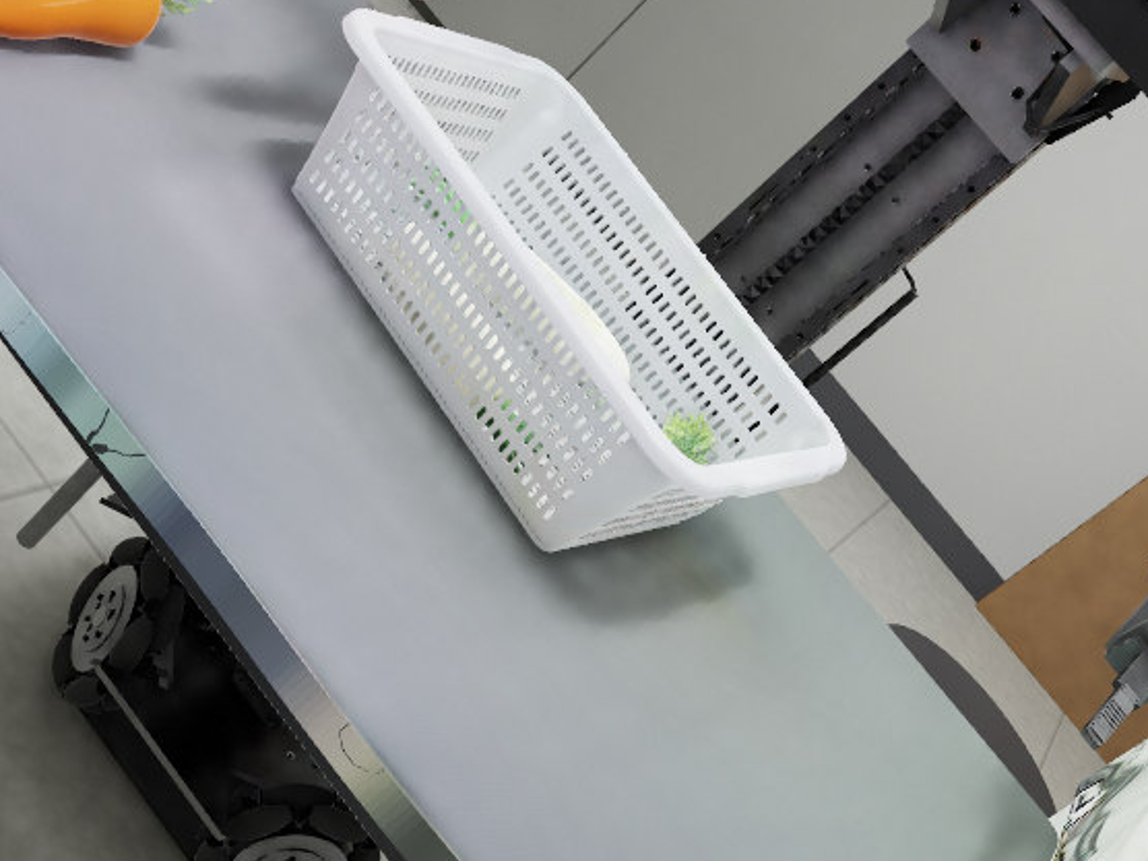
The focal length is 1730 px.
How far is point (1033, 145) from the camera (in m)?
1.440
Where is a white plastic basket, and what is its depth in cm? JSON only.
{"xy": [641, 488], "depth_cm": 89.1}
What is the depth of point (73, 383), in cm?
74.6
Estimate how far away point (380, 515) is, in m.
0.841
